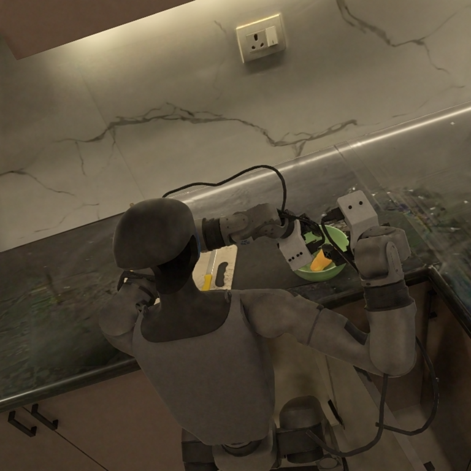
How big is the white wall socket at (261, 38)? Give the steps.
Physical span ≈ 11.8 cm
Endpoints: (238, 46), (282, 31)
Span in the image = sqrt((282 - 238)^2 + (46 - 31)^2) = 46 px
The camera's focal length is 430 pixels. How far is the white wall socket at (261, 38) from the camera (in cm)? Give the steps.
Distance = focal length * physical span / span in the image = 430 * 11.8 / 46 = 110.3 cm
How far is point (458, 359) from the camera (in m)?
1.013
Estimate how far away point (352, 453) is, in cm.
54.0
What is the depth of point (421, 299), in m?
1.062
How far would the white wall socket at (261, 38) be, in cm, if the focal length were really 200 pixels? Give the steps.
Distance = focal length * physical span / span in the image = 200 * 11.8 / 46 = 51.3 cm
